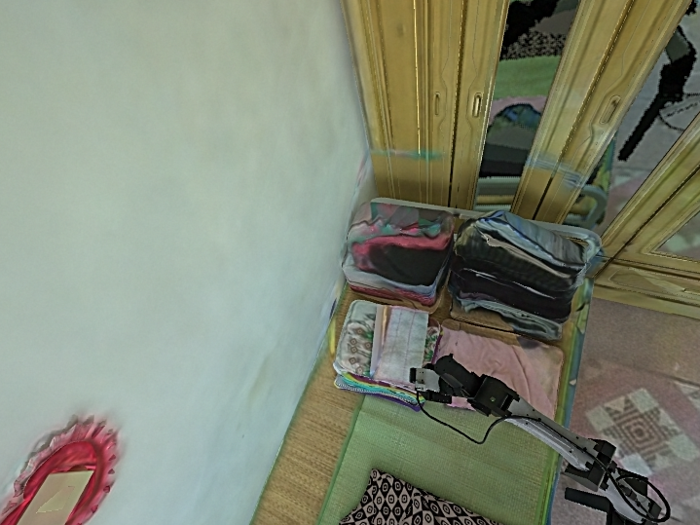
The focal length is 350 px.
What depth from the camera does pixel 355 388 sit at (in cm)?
125.7

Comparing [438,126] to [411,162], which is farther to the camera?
[411,162]

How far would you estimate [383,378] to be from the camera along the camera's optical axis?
44.26 inches

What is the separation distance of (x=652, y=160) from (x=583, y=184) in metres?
0.170

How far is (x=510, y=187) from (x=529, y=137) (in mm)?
227

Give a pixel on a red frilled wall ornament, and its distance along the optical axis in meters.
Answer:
[45, 508], 0.469 meters

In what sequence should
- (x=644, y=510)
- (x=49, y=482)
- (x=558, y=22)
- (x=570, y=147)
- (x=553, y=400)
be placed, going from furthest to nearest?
1. (x=553, y=400)
2. (x=570, y=147)
3. (x=644, y=510)
4. (x=558, y=22)
5. (x=49, y=482)

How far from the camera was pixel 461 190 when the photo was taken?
1410 mm

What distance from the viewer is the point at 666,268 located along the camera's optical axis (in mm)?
1438

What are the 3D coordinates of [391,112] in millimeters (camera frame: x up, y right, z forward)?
(478, 129, 1180)

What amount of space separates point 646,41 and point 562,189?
19.08 inches

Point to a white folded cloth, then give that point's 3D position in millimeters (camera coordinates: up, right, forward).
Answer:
(395, 323), at (-211, 150, 1217)

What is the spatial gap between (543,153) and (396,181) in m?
0.513

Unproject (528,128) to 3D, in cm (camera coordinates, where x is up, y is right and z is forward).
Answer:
(37.6, 49.6, 108.6)

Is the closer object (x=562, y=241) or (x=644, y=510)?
(x=644, y=510)

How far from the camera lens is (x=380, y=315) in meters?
1.238

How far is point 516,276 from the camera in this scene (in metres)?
1.228

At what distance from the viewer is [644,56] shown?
85.3 cm

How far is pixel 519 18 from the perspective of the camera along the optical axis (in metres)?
0.843
